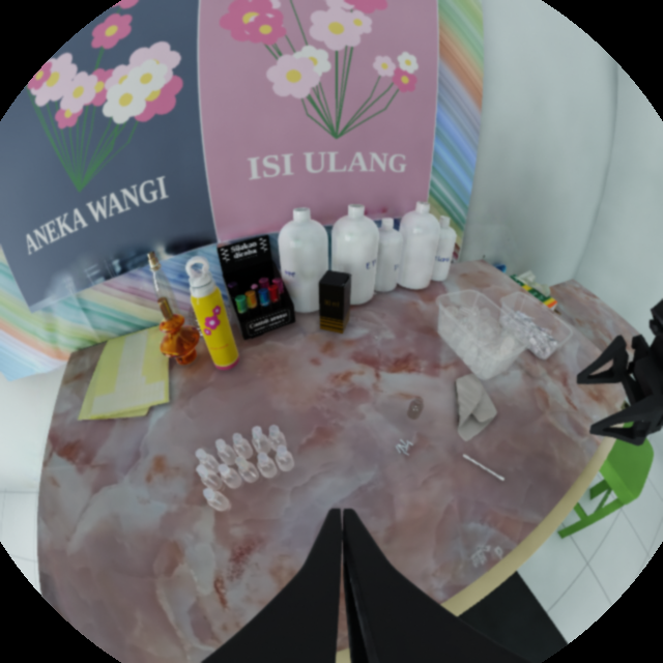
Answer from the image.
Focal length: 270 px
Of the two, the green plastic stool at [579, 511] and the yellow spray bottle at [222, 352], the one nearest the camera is the yellow spray bottle.
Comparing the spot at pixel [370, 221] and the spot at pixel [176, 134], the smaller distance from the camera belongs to the spot at pixel [176, 134].
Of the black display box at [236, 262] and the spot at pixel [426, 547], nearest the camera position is the spot at pixel [426, 547].
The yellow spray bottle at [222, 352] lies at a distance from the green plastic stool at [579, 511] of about 1.31 m.
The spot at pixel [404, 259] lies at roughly 0.60 m from the camera.
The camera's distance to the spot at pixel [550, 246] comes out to 0.96 m.
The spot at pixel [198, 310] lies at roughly 0.35 m from the camera.
